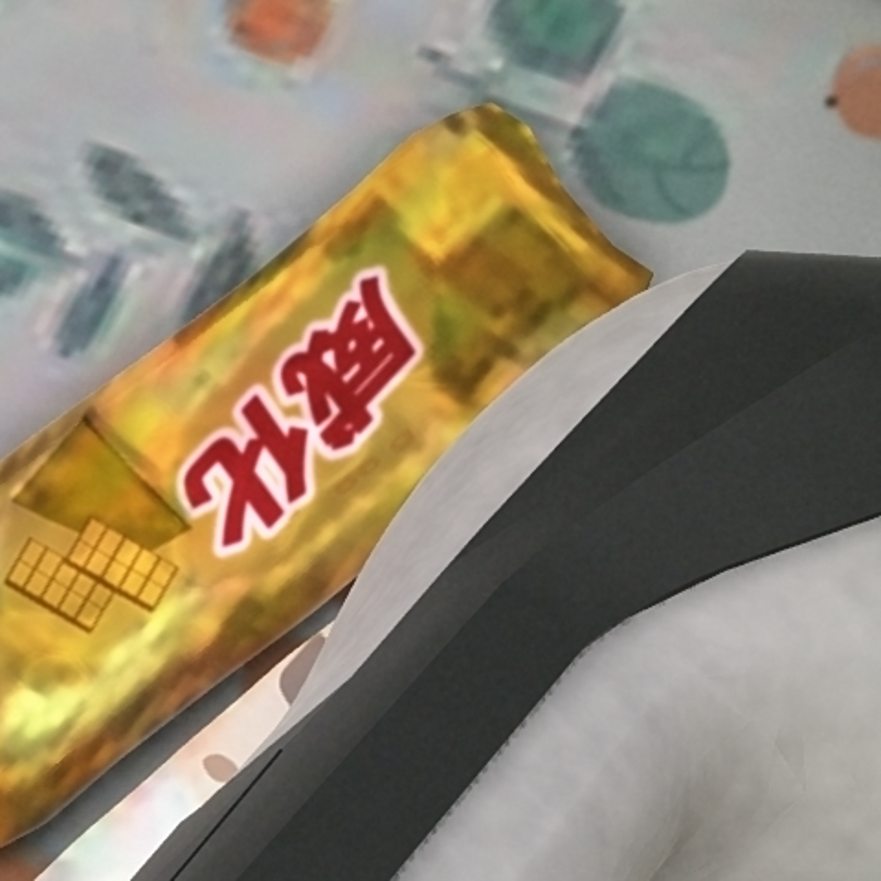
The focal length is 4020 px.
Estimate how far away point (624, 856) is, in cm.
37.5
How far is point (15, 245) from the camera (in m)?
0.89
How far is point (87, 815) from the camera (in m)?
0.85
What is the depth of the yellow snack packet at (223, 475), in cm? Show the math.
True size ≈ 6.6 cm
Edge pixels: (135, 363), (324, 603)
Size in the image = sqrt((324 - 135)^2 + (603 - 363)^2) = 305 px
Distance from the camera = focal length * true size / size in the image = 4020 * 6.6 / 305 = 87.0 cm
